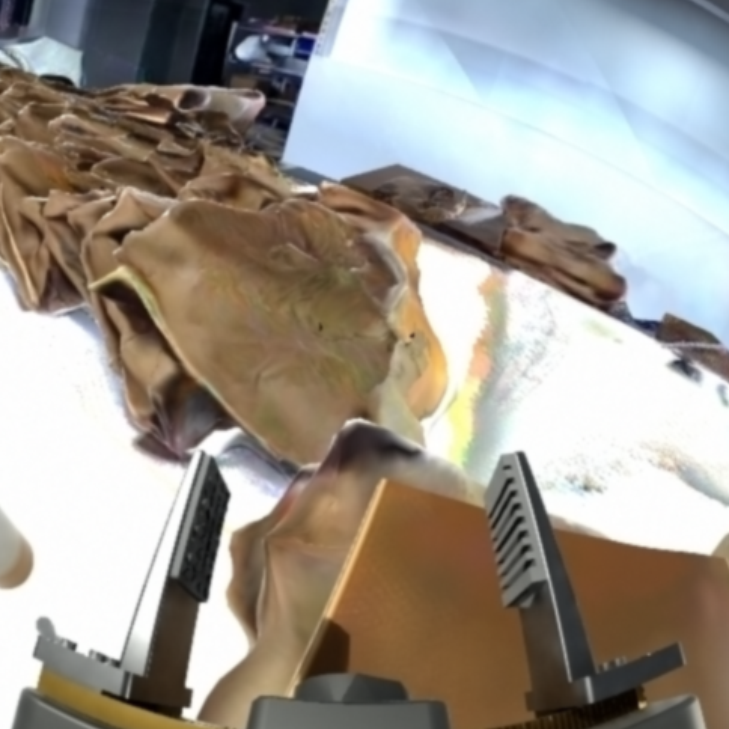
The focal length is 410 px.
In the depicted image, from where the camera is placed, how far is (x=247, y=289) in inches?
15.34

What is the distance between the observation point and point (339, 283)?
456 mm

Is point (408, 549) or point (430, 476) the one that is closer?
point (408, 549)

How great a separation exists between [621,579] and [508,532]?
0.564 feet

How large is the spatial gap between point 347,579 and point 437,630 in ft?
0.156

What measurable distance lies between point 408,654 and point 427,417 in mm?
360

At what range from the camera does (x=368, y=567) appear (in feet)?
0.589

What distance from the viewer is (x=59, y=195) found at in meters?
0.402

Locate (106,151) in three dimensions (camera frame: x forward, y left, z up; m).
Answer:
(0.547, 0.458, 0.352)

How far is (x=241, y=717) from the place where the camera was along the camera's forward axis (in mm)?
121

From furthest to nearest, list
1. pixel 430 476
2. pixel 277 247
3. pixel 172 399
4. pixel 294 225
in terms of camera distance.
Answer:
pixel 294 225 > pixel 277 247 > pixel 172 399 > pixel 430 476

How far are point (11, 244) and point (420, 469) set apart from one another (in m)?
0.590

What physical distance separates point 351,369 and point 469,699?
12.70 inches

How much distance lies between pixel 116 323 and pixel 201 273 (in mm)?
114

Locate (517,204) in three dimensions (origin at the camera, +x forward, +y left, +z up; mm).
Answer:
(1387, -582, 589)

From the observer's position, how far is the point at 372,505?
0.209 metres

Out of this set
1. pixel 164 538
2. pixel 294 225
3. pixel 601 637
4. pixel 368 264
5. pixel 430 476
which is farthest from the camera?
pixel 368 264

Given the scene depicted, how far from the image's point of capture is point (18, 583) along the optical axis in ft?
0.674

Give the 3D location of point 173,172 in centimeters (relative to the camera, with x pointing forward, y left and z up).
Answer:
(53.8, 29.9, 28.7)

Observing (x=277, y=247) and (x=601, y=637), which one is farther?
(x=277, y=247)

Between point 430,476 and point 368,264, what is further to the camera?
point 368,264

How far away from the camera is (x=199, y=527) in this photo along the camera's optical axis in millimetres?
95

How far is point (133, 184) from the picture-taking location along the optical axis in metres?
0.543
